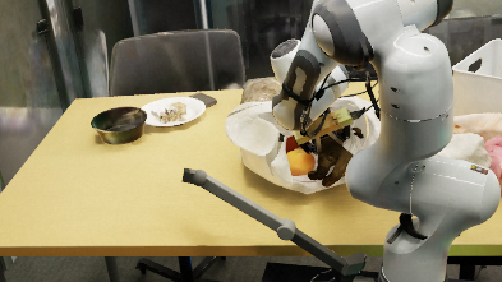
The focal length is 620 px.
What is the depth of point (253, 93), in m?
1.906
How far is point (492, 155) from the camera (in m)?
1.425
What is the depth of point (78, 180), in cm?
175.2
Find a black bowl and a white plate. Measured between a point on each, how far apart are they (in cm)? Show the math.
Black bowl: at (114, 124), depth ≈ 202.9 cm
White plate: at (198, 105), depth ≈ 207.1 cm
Gap across the image ≈ 28.4 cm
Depth gap = 207.1 − 202.9 = 4.2 cm
Distance = √(gap across the image² + depth gap²) = √(28.4² + 4.2²) = 28.7 cm
